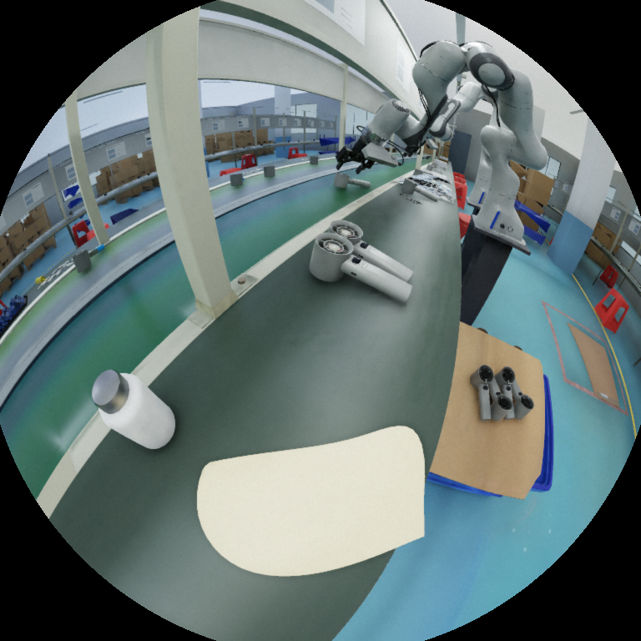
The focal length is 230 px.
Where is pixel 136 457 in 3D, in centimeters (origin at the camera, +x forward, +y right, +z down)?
(15.3, -18.6, 13.9)

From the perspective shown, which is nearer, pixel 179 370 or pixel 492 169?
pixel 179 370

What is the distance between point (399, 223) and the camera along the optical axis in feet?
1.815

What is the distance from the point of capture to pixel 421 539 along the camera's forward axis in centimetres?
53.0

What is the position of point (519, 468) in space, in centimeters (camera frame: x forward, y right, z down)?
(36.6, 53.5, 39.8)

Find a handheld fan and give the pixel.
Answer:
(330,245)

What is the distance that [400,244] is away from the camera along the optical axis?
46.2cm

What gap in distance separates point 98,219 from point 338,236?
2.637ft

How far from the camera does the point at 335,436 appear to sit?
19.7 cm

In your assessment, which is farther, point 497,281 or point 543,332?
point 497,281

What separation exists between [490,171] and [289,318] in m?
1.228

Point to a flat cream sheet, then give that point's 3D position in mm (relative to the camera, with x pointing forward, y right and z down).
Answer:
[311, 518], at (141, -7, 162)

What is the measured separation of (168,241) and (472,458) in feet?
3.074

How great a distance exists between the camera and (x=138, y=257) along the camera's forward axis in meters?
0.426

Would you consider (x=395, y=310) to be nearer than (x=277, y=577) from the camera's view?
No

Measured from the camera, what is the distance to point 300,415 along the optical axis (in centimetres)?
21.0

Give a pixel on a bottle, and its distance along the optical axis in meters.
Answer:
(132, 406), 0.129 meters

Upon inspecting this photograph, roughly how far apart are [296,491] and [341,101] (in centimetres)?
232.8

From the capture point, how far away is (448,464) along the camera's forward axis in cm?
42.1

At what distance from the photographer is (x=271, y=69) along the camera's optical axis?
2.291ft
